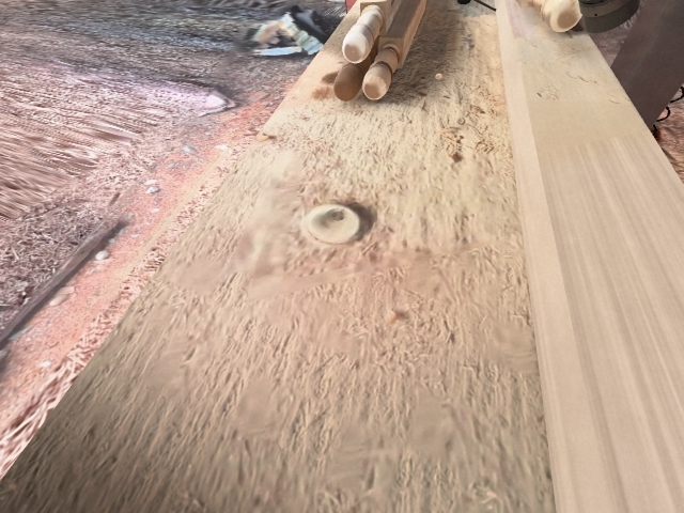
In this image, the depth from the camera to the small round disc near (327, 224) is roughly 52.3 centimetres.
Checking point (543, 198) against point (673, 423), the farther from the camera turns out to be point (543, 198).
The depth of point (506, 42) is 88.5 centimetres.
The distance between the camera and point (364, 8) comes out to 83.5 centimetres.
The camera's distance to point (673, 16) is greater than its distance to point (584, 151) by 33.7 centimetres.
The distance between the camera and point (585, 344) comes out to 30.2 centimetres.
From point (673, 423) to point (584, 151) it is 38.6 centimetres.
